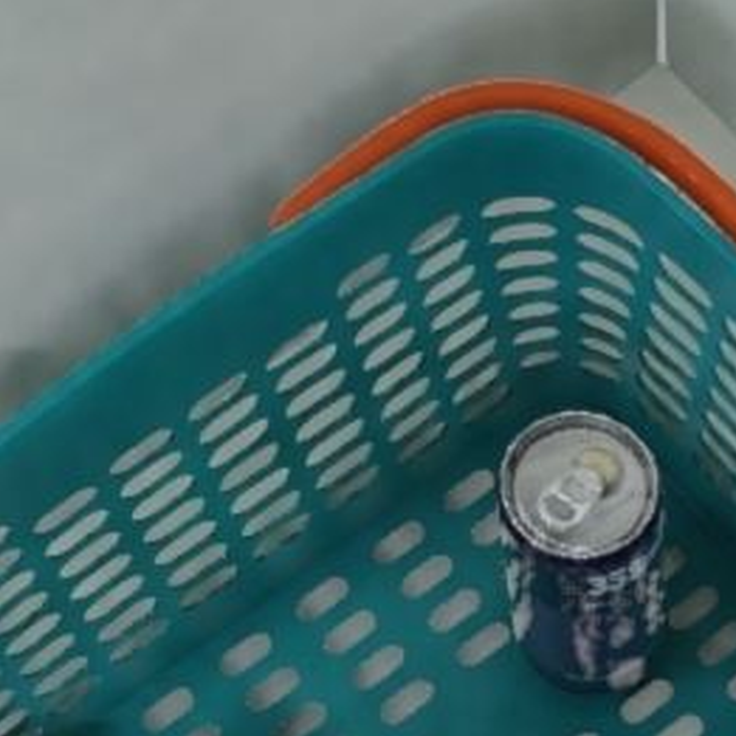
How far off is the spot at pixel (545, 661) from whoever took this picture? That's 113.4 cm.
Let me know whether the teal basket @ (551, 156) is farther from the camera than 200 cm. Nope.
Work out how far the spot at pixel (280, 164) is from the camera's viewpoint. Around 111.4 cm.
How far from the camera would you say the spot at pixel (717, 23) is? Maybe 120.7 cm.
